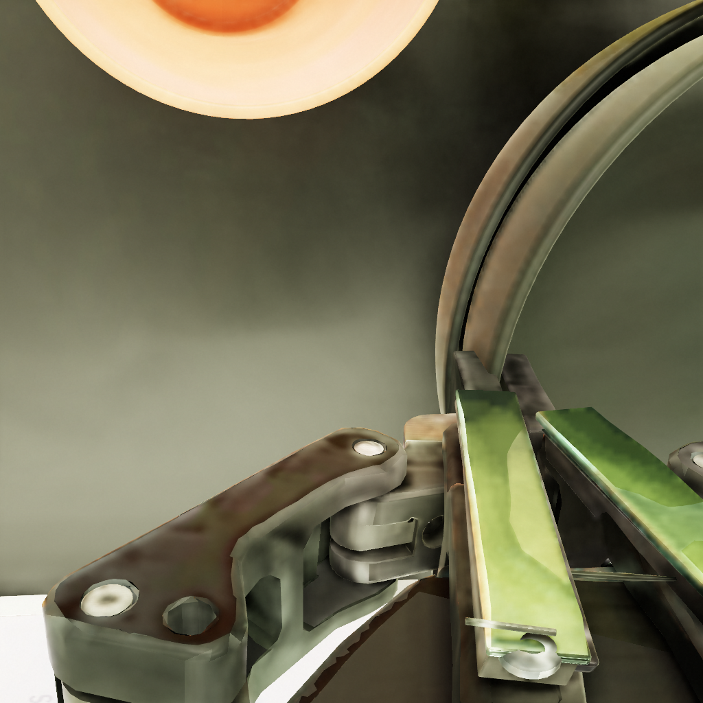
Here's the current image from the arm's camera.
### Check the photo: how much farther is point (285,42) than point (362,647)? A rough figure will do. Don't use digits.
Four inches

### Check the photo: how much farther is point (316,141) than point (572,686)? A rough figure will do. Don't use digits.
Six inches

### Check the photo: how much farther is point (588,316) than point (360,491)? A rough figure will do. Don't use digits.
Four inches

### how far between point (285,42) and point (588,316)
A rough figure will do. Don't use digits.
Four inches

